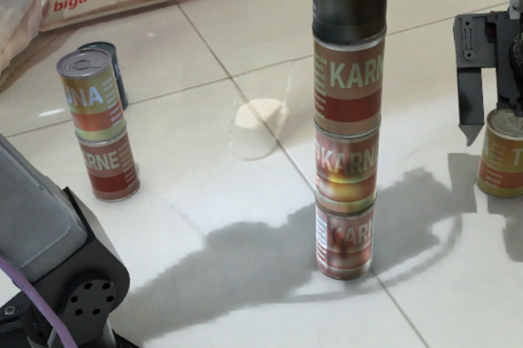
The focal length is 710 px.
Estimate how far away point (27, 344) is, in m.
0.603
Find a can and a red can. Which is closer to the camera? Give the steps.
Can: pixel (79, 68), depth ≈ 68.4 cm
Red can: pixel (346, 234), depth ≈ 62.0 cm
Compare the depths: 62.0 < 68.4
Closer to the camera: red can
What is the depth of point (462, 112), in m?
0.625
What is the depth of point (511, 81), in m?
0.602
